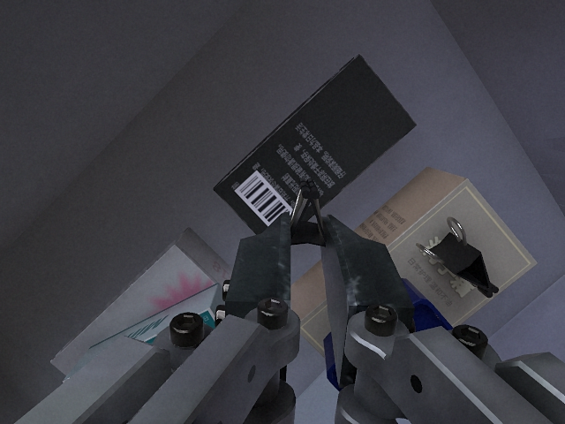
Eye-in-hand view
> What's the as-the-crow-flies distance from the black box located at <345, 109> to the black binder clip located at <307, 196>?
63 mm.
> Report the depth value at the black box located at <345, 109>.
161 mm.
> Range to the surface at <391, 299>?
77 mm.
